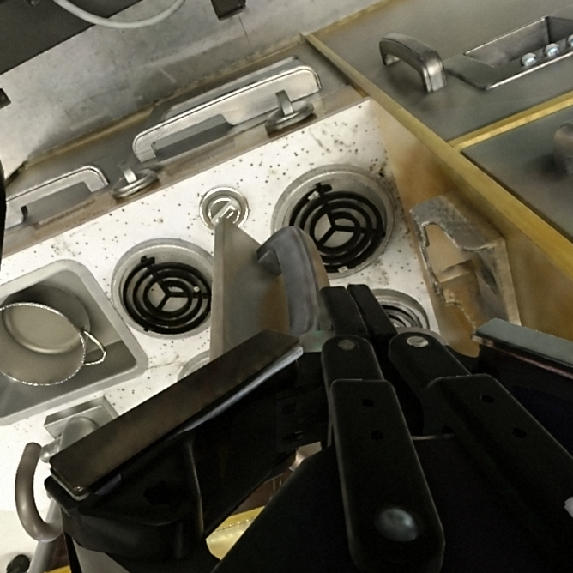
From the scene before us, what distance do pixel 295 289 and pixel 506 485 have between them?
0.16 metres

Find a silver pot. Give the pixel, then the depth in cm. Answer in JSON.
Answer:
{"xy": [22, 324], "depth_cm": 69.8}

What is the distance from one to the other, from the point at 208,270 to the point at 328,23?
0.65m

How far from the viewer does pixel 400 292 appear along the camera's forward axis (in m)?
0.65

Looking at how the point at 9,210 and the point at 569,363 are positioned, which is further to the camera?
the point at 9,210

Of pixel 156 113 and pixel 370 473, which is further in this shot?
pixel 156 113

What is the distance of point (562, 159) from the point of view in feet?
0.98

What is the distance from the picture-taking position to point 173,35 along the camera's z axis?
99.1 centimetres

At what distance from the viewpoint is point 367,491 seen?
7.7cm

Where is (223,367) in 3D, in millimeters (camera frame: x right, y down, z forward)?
(-13, 16, 108)

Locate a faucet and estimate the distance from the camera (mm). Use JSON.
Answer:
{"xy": [27, 465], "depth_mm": 535}

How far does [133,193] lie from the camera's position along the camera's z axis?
1.908 feet

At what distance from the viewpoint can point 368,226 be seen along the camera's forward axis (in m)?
0.58

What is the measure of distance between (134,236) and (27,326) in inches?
9.62

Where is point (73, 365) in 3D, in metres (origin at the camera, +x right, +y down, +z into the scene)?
(-0.284, 0.105, 0.690)

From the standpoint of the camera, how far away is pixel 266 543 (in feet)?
0.25

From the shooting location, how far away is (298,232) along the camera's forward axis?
0.28 meters

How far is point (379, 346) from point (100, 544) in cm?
8.0

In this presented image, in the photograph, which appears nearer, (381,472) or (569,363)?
(381,472)
